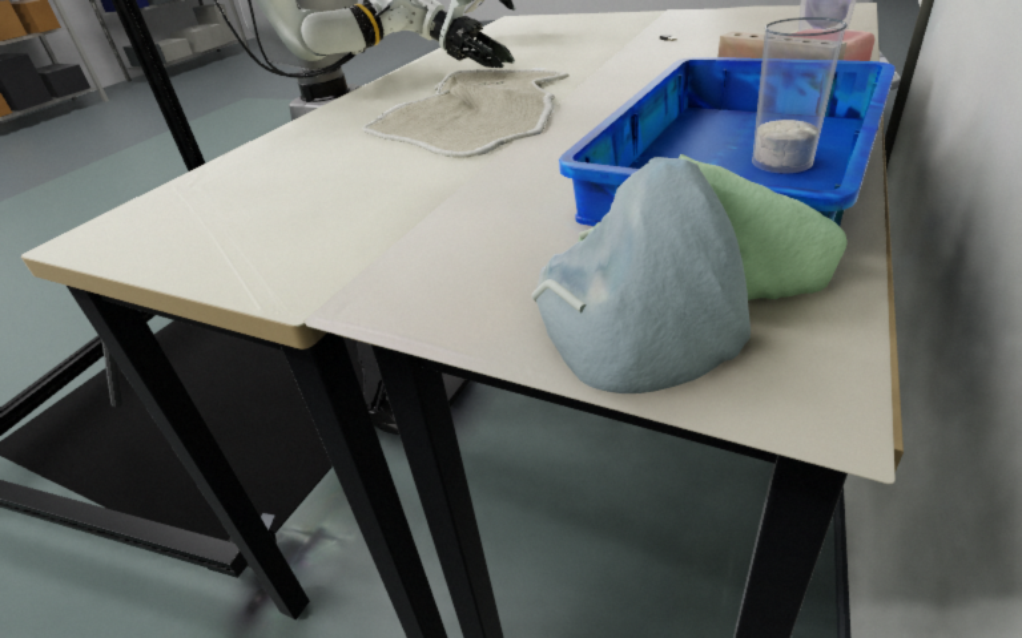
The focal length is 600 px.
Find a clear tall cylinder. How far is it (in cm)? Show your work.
Location: (803, 60)
Edges: (791, 172), (807, 17)
Size in pixels = sqrt((807 - 791)**2 + (172 - 17)**2) = 156 px
Physical size ~ 14.3 cm
Depth = focal length * physical size / size in pixels = 600 * 14.3 / 156 = 55.0 cm
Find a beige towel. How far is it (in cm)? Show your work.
Location: (498, 100)
Edges: (380, 115), (553, 111)
Size in pixels = sqrt((553 - 380)**2 + (115 - 111)**2) = 173 px
Physical size ~ 25.7 cm
Depth = focal length * physical size / size in pixels = 600 * 25.7 / 173 = 89.1 cm
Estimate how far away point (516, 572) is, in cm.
111.6
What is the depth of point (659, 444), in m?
1.323
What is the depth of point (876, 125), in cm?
52.1
